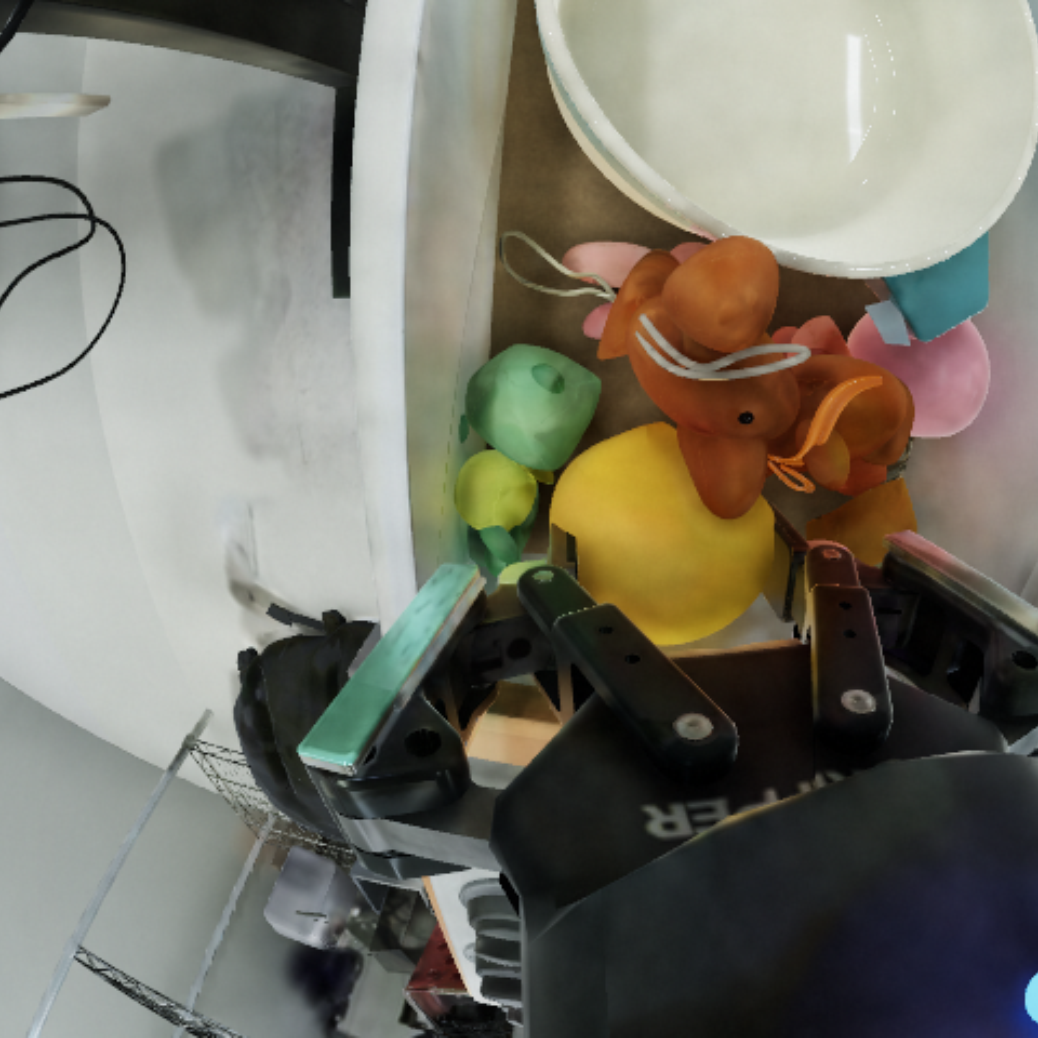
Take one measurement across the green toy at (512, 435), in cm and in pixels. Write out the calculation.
Physical size ≈ 5.3 cm
Edge pixels: (467, 526), (554, 352)
Size in pixels = √((554 - 467)² + (526 - 352)²) = 195 px
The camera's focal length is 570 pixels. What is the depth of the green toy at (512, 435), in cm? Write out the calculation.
Depth = focal length × physical size / size in pixels = 570 × 5.3 / 195 = 15.5 cm
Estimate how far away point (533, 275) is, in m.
0.159
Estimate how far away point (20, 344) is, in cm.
69.5
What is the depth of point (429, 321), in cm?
11.4
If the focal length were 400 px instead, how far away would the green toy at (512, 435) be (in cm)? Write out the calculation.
Depth = focal length × physical size / size in pixels = 400 × 5.3 / 195 = 10.9 cm
